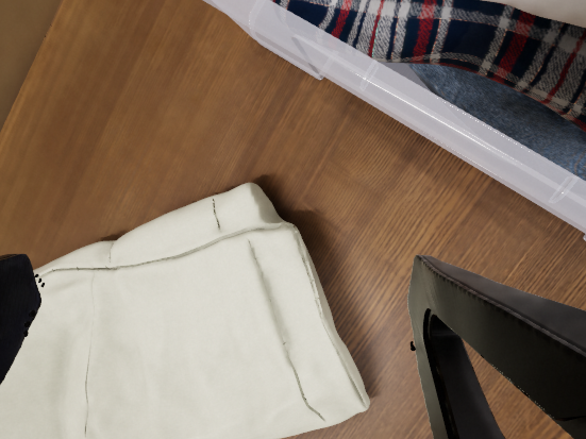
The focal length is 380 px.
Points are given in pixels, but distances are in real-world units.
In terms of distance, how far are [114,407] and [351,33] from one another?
0.302 m

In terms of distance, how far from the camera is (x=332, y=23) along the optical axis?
0.565 feet

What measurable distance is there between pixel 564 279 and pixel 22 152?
455 mm

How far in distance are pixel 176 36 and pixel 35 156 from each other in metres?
0.173

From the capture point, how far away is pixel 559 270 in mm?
241

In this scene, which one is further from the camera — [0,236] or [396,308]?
[0,236]

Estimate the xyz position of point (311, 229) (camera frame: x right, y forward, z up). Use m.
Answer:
(0.014, 0.287, -0.008)

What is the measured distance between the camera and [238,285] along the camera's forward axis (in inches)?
10.09

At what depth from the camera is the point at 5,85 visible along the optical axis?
13.69 inches

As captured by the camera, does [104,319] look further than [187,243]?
Yes

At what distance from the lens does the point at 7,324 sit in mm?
82

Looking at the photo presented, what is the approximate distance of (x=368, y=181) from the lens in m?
0.274

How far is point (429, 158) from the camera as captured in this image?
0.862 feet

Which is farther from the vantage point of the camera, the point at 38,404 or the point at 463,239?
the point at 38,404

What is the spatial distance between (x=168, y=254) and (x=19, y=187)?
19.2cm

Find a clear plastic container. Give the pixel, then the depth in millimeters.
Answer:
(330, 60), 143 millimeters

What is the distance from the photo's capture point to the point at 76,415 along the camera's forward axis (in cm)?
29.9

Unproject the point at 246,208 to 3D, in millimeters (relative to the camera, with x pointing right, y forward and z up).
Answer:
(-33, 267, 7)
